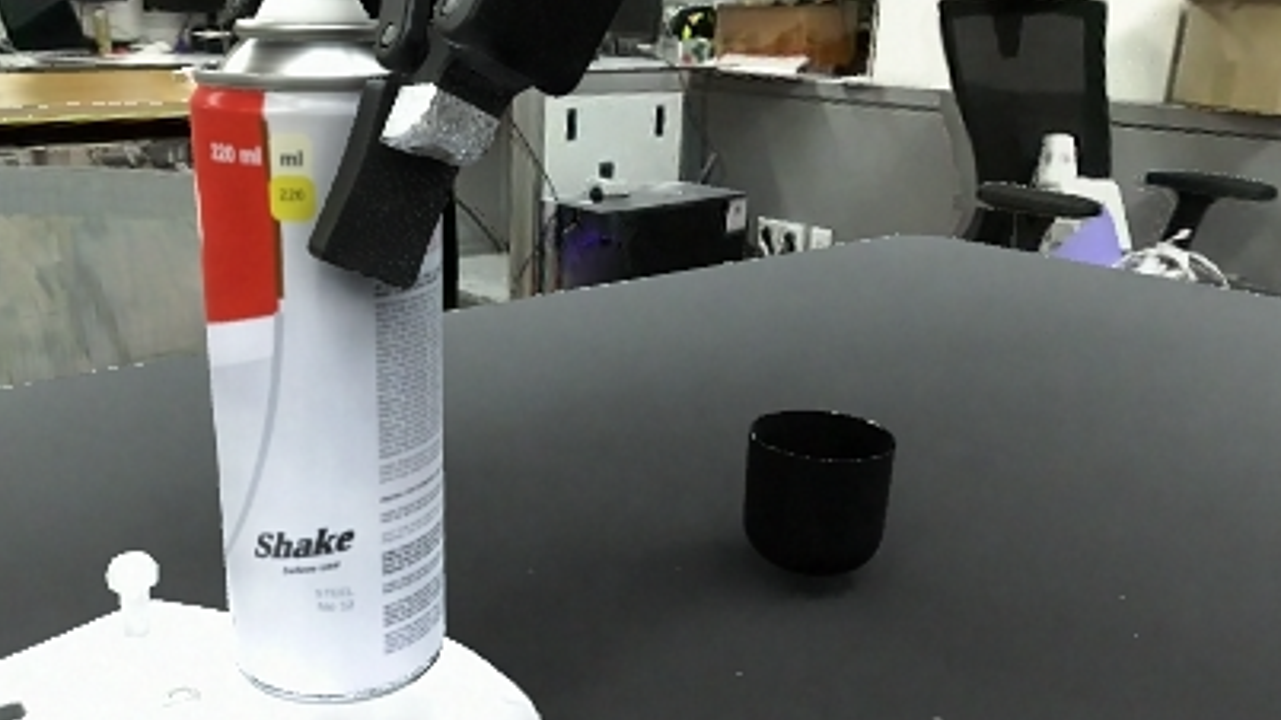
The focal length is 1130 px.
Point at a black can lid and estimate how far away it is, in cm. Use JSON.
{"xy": [795, 504], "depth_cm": 39.4}
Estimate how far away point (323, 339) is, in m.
0.231
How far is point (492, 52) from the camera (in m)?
0.197
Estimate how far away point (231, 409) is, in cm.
24.3
